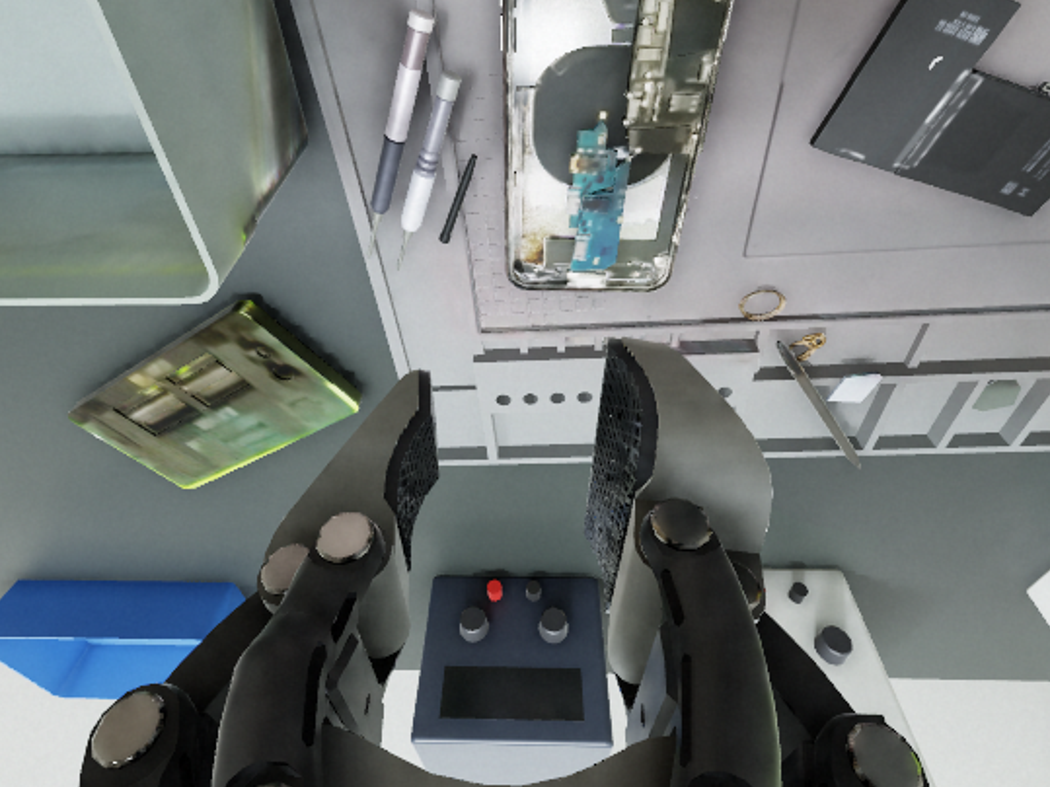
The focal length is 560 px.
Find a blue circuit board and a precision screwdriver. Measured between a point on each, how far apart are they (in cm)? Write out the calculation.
Blue circuit board: at (599, 219), depth ≈ 21.6 cm
Precision screwdriver: at (415, 211), depth ≈ 21.3 cm
Difference in the image plane ≈ 7.1 cm
Depth difference = 21.6 - 21.3 = 0.3 cm
Total distance = √(difference in the image plane² + depth difference²) = √(7.1² + 0.3²) = 7.1 cm
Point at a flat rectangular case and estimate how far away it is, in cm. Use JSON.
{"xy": [207, 402], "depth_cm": 28.6}
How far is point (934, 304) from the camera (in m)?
0.25
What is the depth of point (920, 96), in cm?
18.6
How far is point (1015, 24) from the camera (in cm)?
17.6
